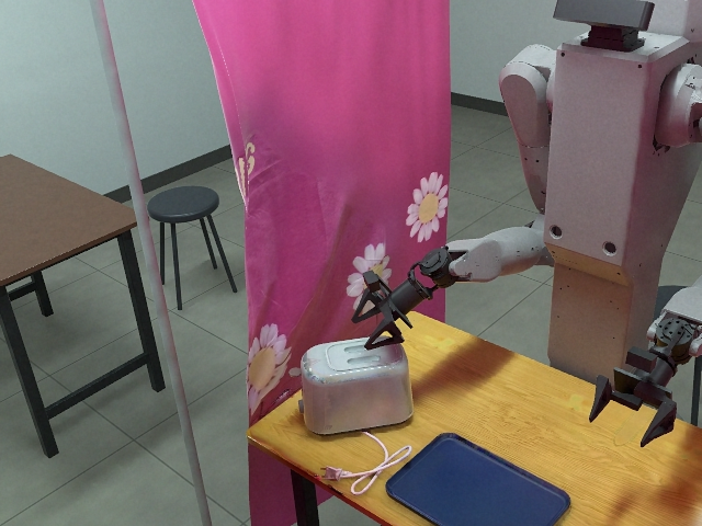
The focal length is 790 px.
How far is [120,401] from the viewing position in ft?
9.891

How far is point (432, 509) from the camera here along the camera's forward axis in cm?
149.7

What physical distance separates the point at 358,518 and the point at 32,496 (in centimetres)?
109.1

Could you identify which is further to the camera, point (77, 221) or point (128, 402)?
point (128, 402)

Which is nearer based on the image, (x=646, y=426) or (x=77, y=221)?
(x=646, y=426)

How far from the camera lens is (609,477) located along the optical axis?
1545 millimetres

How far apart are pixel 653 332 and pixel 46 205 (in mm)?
2183

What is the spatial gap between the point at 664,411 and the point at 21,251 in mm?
2017

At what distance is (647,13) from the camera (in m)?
1.311

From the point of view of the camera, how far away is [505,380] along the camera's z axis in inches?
71.69

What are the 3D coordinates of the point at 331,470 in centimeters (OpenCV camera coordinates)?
(-3.8, 41.5, 157.0)

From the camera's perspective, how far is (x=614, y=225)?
1541 millimetres

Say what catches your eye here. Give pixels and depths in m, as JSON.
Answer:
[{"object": "stool", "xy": [178, 208], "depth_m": 3.405}, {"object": "toaster power cord", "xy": [378, 471], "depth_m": 1.585}, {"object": "dark blue tray", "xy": [460, 466], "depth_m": 1.590}]

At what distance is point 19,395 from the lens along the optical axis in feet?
10.126

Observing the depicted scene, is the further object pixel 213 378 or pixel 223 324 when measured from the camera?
pixel 223 324

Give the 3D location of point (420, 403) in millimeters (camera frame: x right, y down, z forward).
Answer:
(157, 317, 1768)

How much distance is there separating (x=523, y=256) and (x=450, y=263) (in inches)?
9.54

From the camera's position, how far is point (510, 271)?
5.730ft
